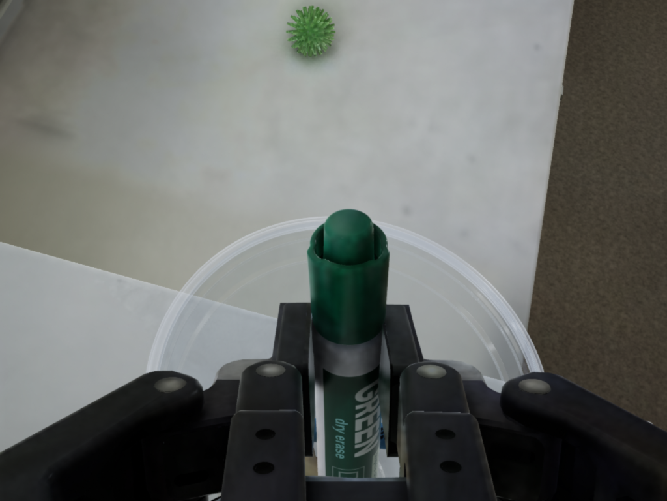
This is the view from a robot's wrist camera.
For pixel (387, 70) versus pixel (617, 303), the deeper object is pixel (617, 303).
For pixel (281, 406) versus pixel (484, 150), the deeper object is pixel (484, 150).
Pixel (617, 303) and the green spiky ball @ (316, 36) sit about 113cm from each other.
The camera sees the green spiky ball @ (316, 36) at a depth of 64cm.
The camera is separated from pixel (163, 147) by 60cm.
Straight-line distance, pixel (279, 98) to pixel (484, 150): 17cm.
